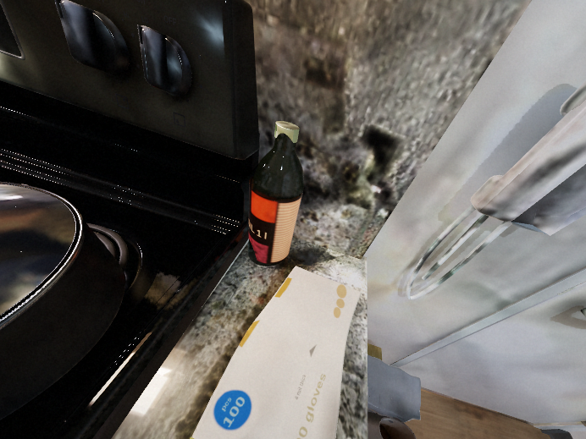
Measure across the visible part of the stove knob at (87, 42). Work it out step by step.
Physical size ≈ 5.3 cm
Edge pixels: (79, 63), (99, 12)
Size in the image = √((99 - 79)² + (63 - 12)²) = 55 px
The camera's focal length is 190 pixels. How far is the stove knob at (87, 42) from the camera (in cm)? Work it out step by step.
Distance from the camera = focal length × physical size / size in the image = 190 × 5.3 / 55 = 18.3 cm
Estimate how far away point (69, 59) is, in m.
0.224
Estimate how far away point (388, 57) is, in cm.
23.6
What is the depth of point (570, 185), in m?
0.280
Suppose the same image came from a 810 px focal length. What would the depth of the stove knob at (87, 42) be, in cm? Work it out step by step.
Distance from the camera = focal length × physical size / size in the image = 810 × 5.3 / 55 = 78.1 cm
